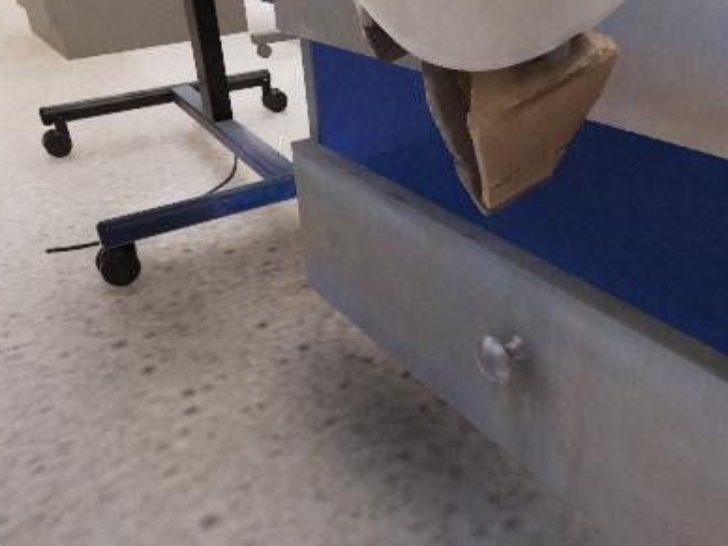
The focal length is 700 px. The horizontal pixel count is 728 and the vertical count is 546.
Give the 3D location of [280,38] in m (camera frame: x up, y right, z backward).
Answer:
(0.664, -0.235, -1.987)

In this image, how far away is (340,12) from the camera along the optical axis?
48.7cm

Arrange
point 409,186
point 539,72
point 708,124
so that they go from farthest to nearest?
point 409,186
point 708,124
point 539,72

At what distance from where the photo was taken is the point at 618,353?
35.6 centimetres

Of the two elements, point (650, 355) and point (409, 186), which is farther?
point (409, 186)

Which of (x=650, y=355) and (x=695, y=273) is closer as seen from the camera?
(x=650, y=355)

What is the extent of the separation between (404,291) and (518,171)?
1.015ft

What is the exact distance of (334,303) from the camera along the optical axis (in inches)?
25.99

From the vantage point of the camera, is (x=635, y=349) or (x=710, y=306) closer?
(x=635, y=349)

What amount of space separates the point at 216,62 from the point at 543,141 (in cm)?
103.9

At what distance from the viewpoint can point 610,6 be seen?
0.15 meters

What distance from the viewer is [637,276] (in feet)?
1.96

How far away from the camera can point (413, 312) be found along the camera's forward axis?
0.53 m

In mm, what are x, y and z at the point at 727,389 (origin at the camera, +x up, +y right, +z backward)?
(-52, 161, -304)

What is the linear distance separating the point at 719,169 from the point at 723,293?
284 millimetres

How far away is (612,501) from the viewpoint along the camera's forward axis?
0.40 metres

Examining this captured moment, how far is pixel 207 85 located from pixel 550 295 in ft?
3.03

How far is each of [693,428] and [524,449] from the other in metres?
0.15

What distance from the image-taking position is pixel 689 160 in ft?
2.68

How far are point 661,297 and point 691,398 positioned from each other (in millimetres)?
264

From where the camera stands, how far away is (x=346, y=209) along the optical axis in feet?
1.89

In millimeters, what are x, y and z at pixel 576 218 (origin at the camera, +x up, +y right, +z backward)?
(56, 217, -703)

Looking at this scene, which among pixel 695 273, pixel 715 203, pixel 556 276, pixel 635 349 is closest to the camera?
pixel 635 349
